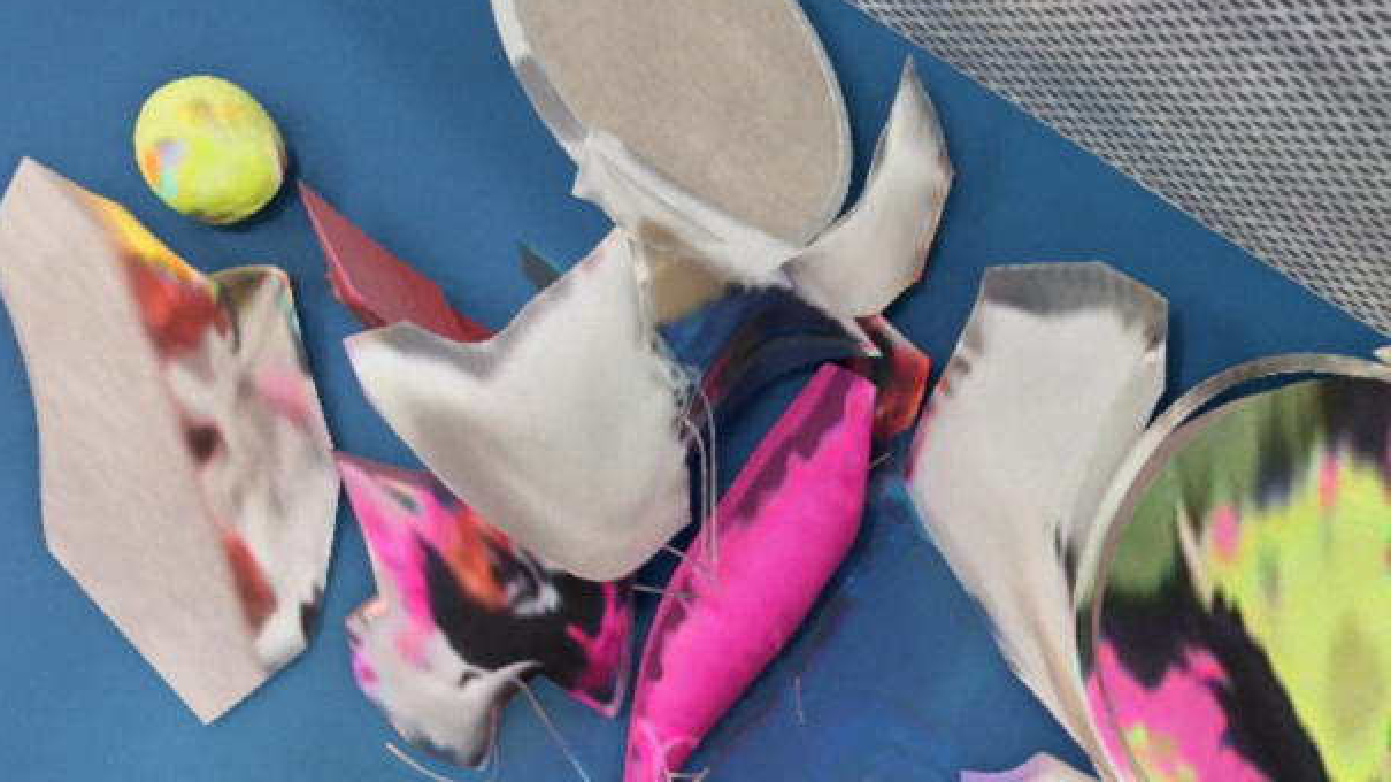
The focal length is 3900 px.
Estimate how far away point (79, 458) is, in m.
1.69
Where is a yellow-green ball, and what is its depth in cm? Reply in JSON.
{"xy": [189, 155], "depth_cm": 170.1}
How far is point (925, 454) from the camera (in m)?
1.69
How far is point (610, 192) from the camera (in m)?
1.59
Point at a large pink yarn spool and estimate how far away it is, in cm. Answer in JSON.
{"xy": [686, 686], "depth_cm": 165.5}
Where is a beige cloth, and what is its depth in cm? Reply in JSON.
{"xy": [132, 415], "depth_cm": 168.2}
